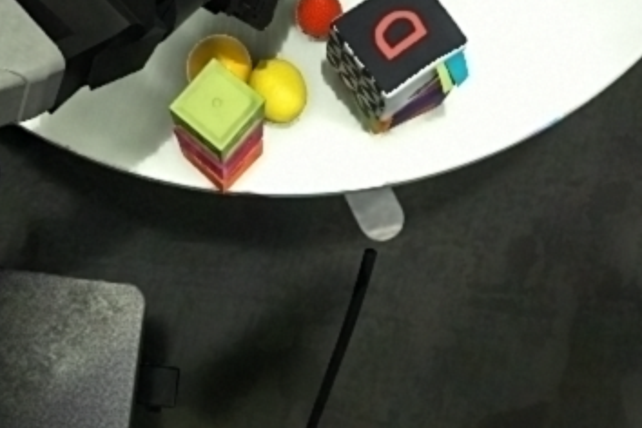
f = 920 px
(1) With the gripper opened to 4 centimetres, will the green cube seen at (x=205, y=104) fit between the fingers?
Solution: No
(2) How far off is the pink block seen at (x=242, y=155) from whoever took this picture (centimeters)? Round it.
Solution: 80 centimetres
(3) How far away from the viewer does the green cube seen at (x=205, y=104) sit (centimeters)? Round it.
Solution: 71 centimetres
